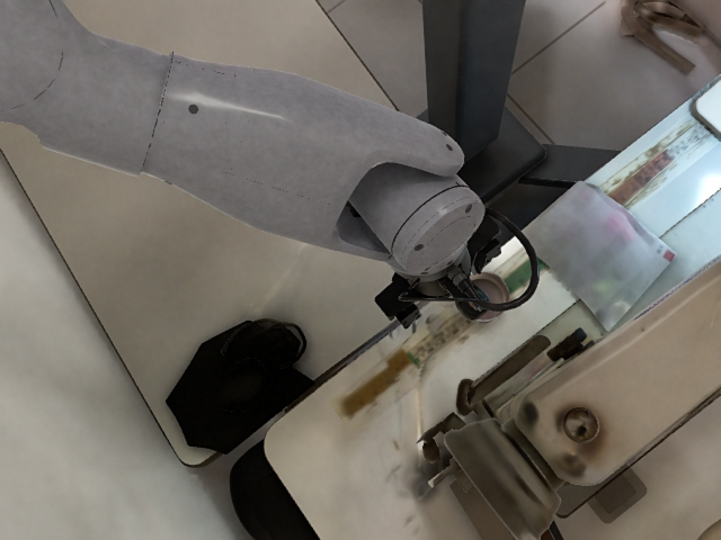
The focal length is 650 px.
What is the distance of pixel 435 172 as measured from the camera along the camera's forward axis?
1.515 ft

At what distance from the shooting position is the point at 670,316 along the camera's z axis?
558 mm

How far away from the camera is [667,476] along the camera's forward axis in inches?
28.88

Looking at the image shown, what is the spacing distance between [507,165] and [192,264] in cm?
81.4

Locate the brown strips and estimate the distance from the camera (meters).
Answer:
(626, 15), 1.630 meters

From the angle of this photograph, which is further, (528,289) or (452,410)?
(452,410)

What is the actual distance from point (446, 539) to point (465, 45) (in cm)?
64.6

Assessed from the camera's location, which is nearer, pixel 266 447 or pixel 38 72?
pixel 38 72

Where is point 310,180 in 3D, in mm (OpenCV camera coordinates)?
(-33, -59, 435)

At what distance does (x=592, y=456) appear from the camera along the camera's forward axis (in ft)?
1.781

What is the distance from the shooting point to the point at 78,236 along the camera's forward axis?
0.896 metres

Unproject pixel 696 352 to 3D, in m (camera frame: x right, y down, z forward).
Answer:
(0.282, 0.069, 0.550)

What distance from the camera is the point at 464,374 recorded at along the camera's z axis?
0.783 metres

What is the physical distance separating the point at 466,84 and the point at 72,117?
75.9 cm

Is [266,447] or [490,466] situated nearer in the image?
[490,466]

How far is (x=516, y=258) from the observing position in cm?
80.4

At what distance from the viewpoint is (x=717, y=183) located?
2.604 feet

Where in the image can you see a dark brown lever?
[518, 365]

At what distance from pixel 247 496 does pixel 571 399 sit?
452 millimetres
